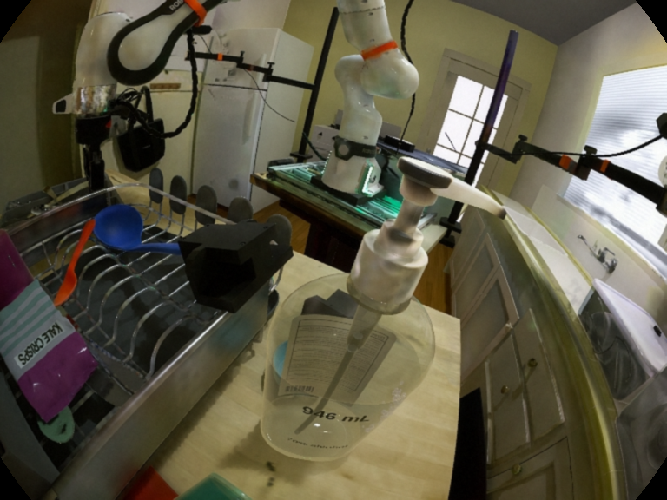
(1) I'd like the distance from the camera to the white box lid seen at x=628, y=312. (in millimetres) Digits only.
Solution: 415
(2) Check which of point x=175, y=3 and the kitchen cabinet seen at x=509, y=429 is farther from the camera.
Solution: kitchen cabinet seen at x=509, y=429
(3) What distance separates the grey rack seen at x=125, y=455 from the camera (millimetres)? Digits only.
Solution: 97
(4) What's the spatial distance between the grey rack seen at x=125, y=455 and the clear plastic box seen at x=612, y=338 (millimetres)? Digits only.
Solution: 859
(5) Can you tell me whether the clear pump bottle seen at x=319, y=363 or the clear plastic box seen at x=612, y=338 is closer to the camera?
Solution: clear pump bottle
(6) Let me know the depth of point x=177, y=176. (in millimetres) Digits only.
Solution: 341
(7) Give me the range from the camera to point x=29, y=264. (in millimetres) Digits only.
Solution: 201
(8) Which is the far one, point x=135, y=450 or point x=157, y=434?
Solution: point x=157, y=434
